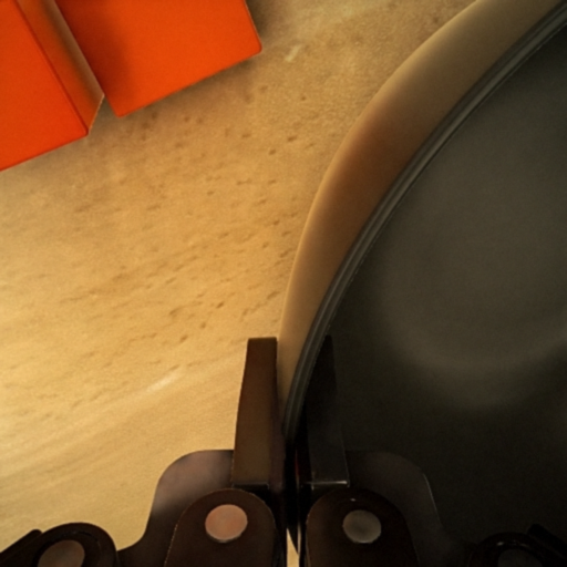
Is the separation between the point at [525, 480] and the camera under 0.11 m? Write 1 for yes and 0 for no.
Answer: 0
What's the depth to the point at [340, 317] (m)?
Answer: 0.148
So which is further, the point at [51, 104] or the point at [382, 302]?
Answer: point at [382, 302]
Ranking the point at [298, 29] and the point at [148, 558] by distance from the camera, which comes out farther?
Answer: point at [298, 29]
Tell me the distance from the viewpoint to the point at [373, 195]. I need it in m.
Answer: 0.072
